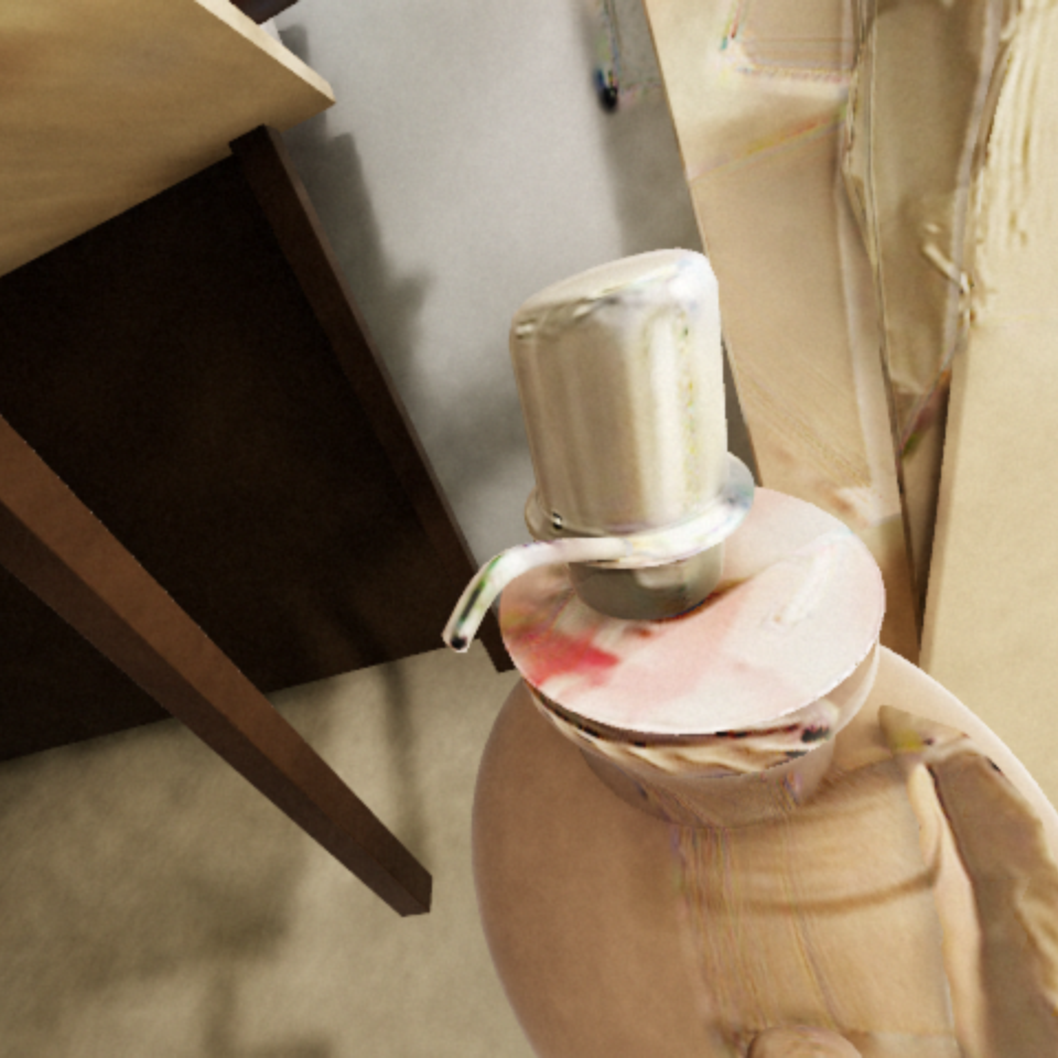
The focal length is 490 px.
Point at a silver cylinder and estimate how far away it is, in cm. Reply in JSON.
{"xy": [631, 424], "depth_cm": 14.8}
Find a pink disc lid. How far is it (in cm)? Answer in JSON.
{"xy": [735, 653], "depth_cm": 16.9}
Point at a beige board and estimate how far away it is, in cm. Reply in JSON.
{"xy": [948, 65], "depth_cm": 27.9}
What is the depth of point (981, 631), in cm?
35.4
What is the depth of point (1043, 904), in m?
0.153
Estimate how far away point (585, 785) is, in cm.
23.9
